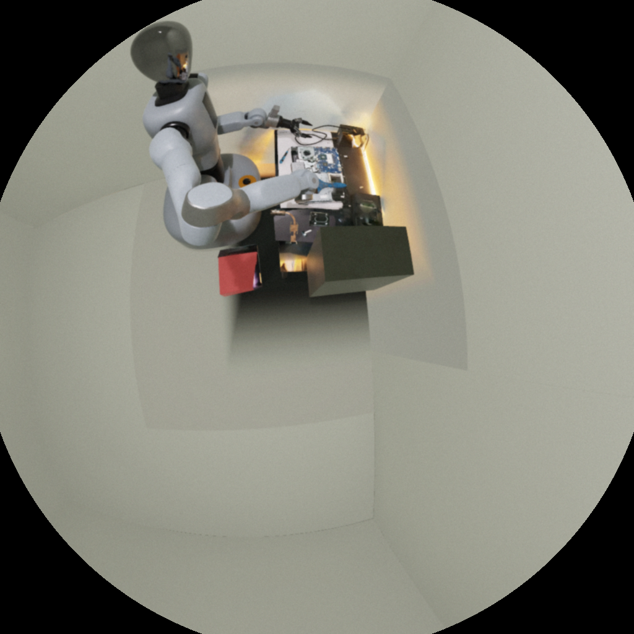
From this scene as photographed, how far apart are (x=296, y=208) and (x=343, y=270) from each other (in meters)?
0.515

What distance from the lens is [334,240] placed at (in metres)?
0.664

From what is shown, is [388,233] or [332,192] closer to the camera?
[388,233]

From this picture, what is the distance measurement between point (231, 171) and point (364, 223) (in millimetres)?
745

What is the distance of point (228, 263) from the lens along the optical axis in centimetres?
115.6

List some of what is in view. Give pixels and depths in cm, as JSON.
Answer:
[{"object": "dark grey laptop cover", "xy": [304, 221], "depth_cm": 99.0}, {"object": "white desk mat", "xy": [286, 142], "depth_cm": 100.0}, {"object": "large dark box", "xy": [338, 260], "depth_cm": 66.3}]

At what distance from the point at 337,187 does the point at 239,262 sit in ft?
2.091

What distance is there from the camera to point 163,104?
1.232 feet

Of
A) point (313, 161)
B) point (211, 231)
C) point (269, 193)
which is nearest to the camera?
point (211, 231)

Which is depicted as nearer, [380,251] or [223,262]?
[380,251]

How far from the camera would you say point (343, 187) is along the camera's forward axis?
1025 millimetres

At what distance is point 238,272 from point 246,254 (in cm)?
10.7

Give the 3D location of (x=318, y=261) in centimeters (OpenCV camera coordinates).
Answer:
(0.5, -17.6, 72.6)

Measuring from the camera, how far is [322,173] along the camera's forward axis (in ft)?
3.339

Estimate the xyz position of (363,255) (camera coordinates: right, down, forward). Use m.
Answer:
(0.142, -0.187, 0.678)

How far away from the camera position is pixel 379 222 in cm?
101.8

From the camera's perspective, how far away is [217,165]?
790 millimetres

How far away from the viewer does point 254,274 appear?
46.47 inches
